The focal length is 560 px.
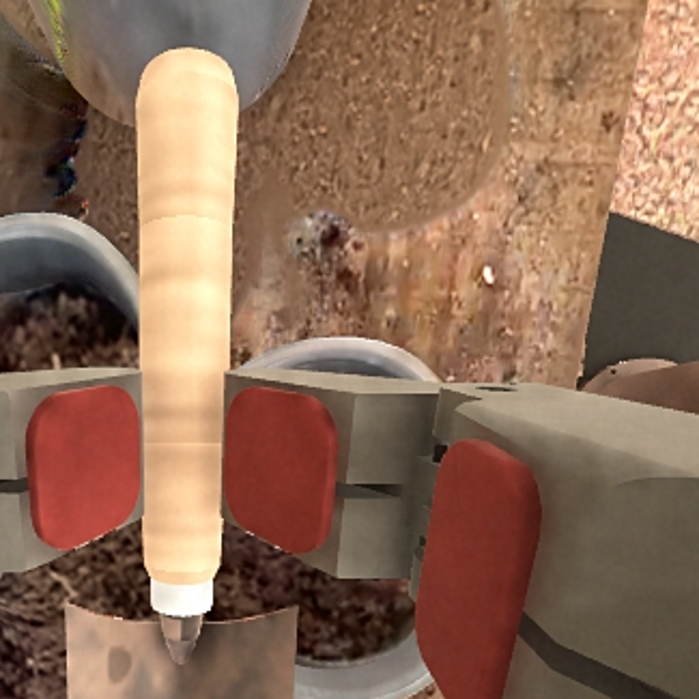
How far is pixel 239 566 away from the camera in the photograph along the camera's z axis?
0.555 feet

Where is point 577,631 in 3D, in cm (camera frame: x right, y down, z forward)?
(1.9, 2.5, 5.2)

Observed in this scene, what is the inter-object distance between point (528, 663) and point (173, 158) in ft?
0.391

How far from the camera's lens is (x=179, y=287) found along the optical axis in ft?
0.420

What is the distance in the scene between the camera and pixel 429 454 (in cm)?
10.4

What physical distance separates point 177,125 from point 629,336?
813 millimetres

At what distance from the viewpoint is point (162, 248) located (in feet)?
0.425

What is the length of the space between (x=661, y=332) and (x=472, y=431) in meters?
0.867

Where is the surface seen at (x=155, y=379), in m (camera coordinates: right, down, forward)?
(-0.045, 0.007, 0.125)

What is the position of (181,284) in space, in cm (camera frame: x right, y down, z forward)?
(-3.9, -1.4, 12.8)

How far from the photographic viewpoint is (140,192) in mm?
136

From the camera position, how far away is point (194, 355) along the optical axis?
0.127m

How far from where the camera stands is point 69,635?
11.3 cm

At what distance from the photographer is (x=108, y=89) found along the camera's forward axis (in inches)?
8.40

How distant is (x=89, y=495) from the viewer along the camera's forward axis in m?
0.098
